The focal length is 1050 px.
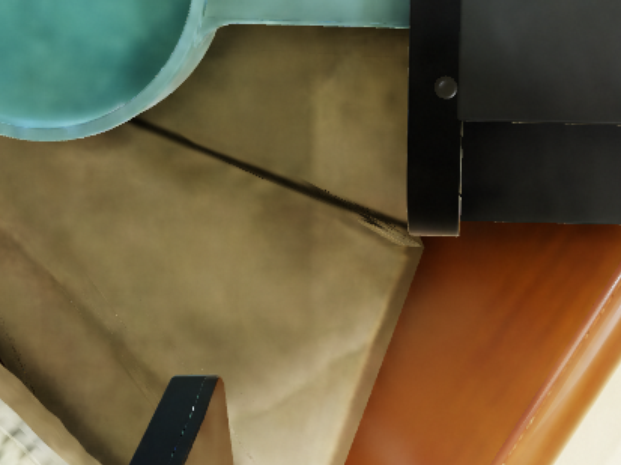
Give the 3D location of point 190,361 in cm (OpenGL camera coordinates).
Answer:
(-2.7, -3.0, -25.6)

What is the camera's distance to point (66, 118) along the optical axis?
0.23 m

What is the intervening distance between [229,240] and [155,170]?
0.02 m

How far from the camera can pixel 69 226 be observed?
0.848ft

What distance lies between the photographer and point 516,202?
215mm

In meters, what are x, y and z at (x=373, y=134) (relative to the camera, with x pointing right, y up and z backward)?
(0.014, 0.022, -0.233)

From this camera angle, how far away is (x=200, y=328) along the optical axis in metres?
0.25

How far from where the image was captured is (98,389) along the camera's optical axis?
0.26 m

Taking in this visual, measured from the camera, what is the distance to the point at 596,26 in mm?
175

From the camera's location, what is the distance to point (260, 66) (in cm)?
23.8

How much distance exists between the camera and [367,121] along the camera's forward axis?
233 mm

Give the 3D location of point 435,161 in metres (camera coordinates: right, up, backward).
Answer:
(0.022, 0.012, -0.183)

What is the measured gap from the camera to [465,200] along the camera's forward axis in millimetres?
217

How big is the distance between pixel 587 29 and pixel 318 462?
0.410 ft
